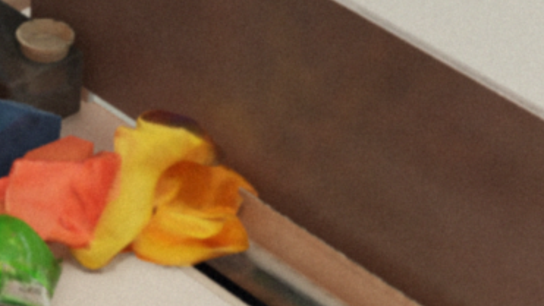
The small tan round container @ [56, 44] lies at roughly 2.77 meters from the camera.
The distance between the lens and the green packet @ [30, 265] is 2.48 meters.
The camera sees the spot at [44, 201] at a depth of 2.55 meters.
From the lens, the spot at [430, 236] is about 2.48 meters away.
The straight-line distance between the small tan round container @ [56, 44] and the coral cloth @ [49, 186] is 0.29 meters.
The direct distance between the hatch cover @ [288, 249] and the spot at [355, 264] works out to 0.10 meters.
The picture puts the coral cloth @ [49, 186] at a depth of 2.55 meters.
